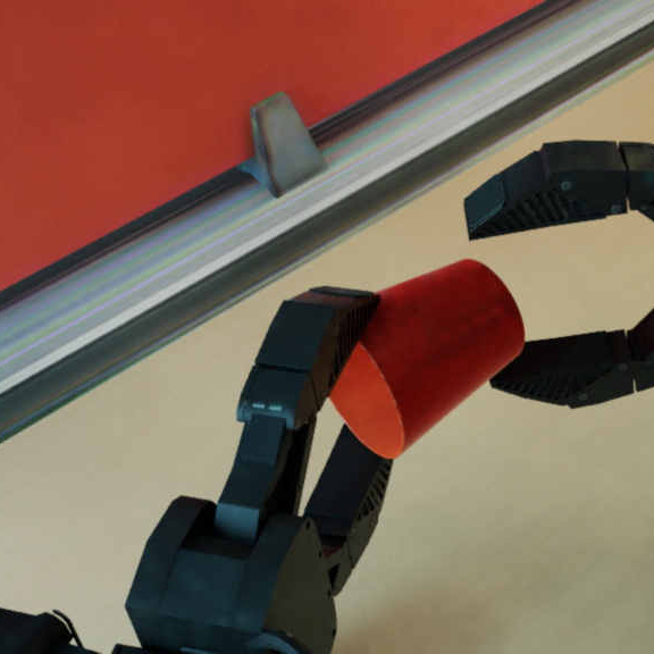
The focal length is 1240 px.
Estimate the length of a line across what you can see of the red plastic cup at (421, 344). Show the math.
Real span ≈ 10.5 cm
Edges: (339, 414), (500, 278)
Span in pixels = √((500 - 339)² + (414 - 278)²) = 211 px
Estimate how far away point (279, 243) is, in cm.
100.9
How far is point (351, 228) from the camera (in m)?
1.052
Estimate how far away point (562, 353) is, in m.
0.641
